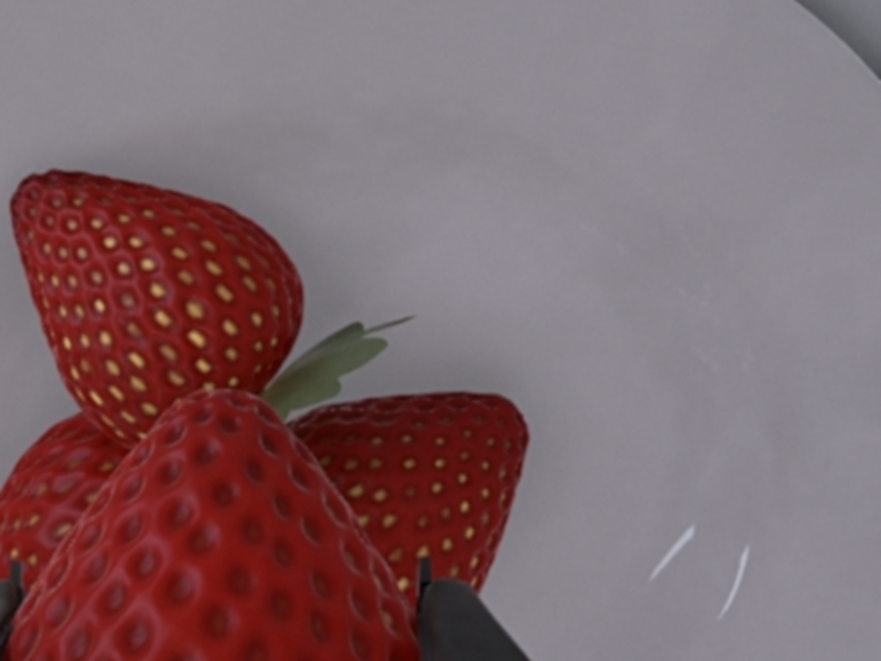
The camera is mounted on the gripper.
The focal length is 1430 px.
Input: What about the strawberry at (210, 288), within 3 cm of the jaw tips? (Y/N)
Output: N
